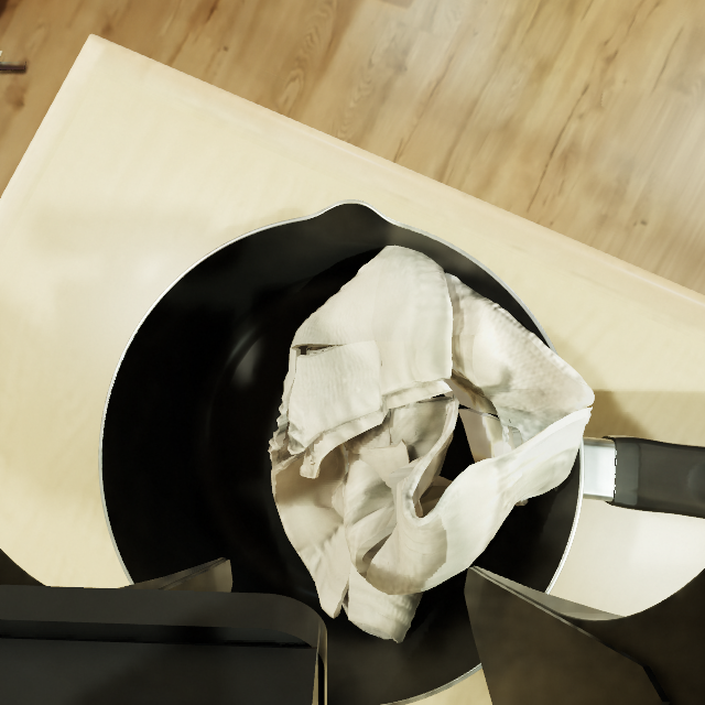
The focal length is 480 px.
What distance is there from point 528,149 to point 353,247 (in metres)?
0.999

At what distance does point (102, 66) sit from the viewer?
337 mm

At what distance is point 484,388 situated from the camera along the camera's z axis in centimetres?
20.4

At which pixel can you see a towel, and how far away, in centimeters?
(419,320), 20.2 centimeters

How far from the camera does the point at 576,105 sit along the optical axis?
106.9cm

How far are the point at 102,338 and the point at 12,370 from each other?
6.7cm

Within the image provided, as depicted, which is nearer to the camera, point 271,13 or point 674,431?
point 674,431

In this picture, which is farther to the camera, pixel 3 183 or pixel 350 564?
pixel 3 183

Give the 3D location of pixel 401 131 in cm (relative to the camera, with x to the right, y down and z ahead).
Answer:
(11.4, -51.1, 111.4)

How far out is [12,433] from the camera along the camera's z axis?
1.041ft

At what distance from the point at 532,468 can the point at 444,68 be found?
3.870 feet

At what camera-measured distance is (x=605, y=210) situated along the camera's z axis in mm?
1039

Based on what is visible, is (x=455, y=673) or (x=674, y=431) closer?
(x=455, y=673)

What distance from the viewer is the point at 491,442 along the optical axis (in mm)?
235

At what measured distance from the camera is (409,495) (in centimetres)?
17.0

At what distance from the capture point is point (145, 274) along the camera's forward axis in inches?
12.47

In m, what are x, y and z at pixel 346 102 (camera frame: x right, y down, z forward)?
(-0.014, -0.590, 1.138)

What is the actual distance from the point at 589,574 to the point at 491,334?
0.164 meters
